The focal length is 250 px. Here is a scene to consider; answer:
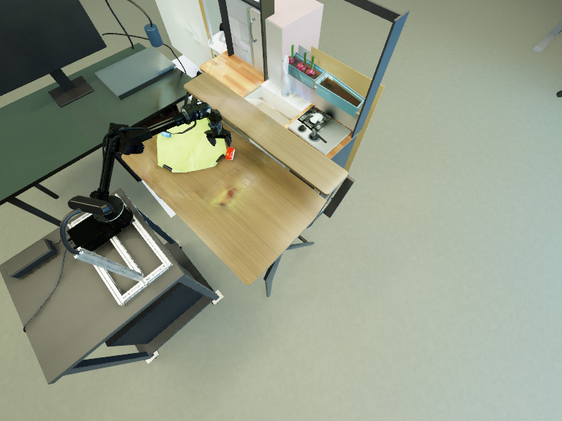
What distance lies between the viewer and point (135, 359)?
3.734 ft

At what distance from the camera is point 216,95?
1.047 metres

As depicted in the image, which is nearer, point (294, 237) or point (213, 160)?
point (294, 237)

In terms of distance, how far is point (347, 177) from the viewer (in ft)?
2.912

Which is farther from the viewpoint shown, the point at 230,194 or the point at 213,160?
the point at 213,160

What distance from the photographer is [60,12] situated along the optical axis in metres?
1.118

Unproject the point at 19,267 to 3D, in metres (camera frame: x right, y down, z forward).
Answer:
(-0.877, 0.190, 0.833)

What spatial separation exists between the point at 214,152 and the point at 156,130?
13.09 inches

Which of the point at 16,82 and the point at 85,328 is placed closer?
the point at 85,328

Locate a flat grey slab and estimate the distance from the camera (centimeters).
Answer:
[139, 77], 136.9 centimeters

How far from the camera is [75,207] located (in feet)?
1.793

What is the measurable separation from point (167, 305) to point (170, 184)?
0.527 meters

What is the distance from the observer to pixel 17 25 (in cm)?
105.3

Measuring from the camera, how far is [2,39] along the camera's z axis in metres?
1.050

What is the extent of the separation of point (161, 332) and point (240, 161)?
38.15 inches

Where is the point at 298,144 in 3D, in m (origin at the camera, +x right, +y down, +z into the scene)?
(0.061, -0.246, 0.934)

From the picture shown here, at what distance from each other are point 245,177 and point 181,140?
352mm

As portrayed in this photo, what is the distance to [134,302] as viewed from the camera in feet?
2.690

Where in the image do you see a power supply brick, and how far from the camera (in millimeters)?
[17,269], 831 millimeters
